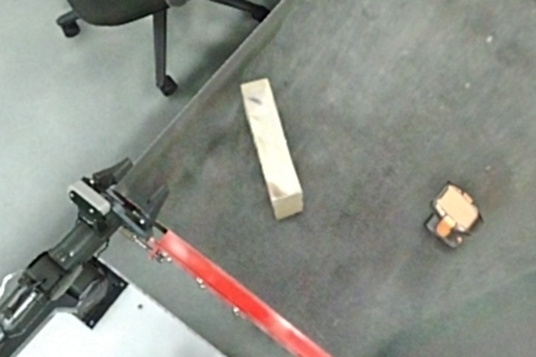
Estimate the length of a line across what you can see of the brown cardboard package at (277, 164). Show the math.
Physical size ≈ 26.8 cm
Endpoints: (253, 82), (292, 215)
Size in the image = √((292 − 253)² + (215 − 82)²) = 139 px
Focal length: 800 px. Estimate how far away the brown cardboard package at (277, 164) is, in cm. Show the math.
Distance = focal length × physical size / size in the image = 800 × 26.8 / 139 = 154.2 cm
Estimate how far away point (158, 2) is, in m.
2.18
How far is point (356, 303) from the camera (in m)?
1.50
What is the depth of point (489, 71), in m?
1.71
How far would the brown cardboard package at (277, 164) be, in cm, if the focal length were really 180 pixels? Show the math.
Distance = focal length × physical size / size in the image = 180 × 26.8 / 139 = 34.7 cm
